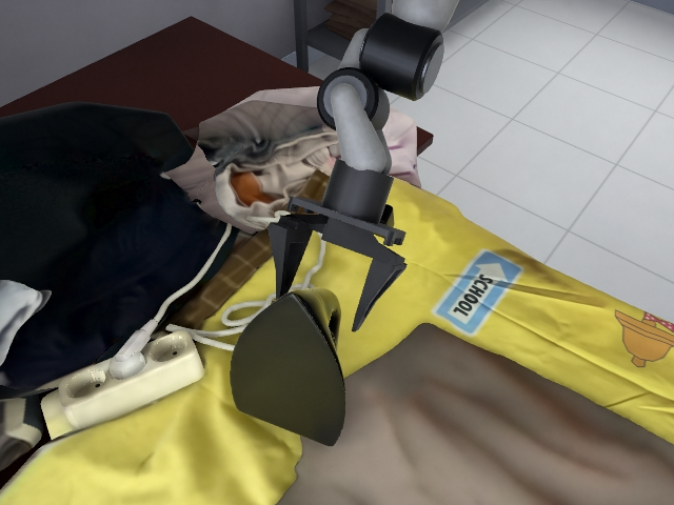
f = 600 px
The distance of the black electric iron seen at (292, 375) from the white power strip seen at (110, 394) is about 20 centimeters.
The surface at (97, 295) lies at roughly 68 centimeters from the camera.
The actual distance between the surface at (42, 179) and the white cord seen at (200, 335) is close to 25 centimeters.
Of the black electric iron seen at (292, 375) and the surface at (251, 63), the camera is farther from the surface at (251, 63).
Of the surface at (274, 485) and the surface at (42, 179), the camera is farther from the surface at (42, 179).
